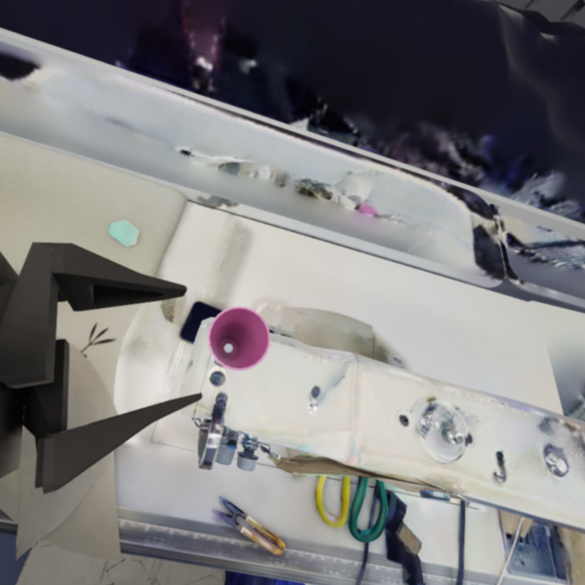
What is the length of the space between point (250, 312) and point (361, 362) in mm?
172

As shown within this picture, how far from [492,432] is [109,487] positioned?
1.547 ft

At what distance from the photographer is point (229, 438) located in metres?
0.318

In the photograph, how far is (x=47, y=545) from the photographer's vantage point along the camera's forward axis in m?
0.666

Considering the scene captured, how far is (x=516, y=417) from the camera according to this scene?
332 millimetres

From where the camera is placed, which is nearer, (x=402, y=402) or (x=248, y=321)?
(x=248, y=321)

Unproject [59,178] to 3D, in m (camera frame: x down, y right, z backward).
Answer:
(-0.212, -0.432, -0.439)

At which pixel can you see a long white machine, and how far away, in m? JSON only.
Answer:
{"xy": [487, 449], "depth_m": 0.310}

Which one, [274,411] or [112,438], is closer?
[112,438]

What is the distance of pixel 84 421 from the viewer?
1.239ft

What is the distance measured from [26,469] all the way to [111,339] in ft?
0.617

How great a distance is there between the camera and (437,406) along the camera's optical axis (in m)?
0.305

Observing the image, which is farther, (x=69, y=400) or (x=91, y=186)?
(x=91, y=186)

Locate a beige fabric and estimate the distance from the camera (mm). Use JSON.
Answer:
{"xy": [86, 535], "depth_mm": 347}

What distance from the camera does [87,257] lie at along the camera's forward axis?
13.9cm

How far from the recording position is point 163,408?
14.6 centimetres

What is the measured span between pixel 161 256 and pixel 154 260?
2.0 cm

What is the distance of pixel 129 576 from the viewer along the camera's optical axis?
0.708m

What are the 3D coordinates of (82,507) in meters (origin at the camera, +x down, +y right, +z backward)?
(0.283, -0.281, -0.353)

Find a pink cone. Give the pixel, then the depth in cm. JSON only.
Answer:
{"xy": [236, 333], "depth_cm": 20.7}
